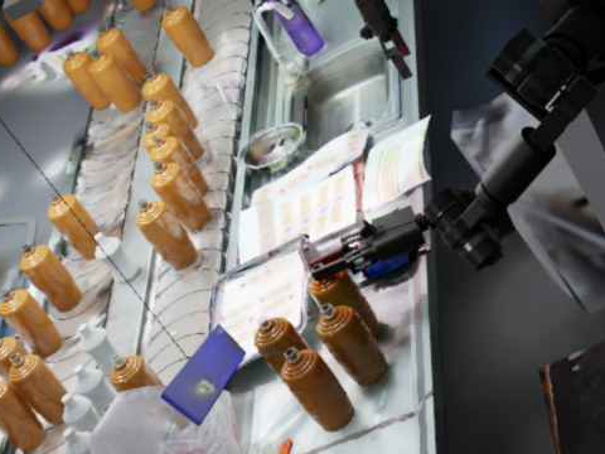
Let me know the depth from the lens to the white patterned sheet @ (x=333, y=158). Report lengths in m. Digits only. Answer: 4.29
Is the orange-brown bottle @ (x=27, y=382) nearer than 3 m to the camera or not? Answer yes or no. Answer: No
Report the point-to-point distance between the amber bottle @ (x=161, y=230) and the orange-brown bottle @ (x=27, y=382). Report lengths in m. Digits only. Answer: 0.49
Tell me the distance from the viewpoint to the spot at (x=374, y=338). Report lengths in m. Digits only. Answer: 3.71
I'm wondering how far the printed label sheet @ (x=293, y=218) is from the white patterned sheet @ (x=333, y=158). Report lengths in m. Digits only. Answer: 0.20
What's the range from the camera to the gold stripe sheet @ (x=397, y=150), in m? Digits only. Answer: 4.17
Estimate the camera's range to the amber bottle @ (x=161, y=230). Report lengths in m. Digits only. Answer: 4.19
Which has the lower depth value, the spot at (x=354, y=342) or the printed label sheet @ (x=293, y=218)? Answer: spot at (x=354, y=342)
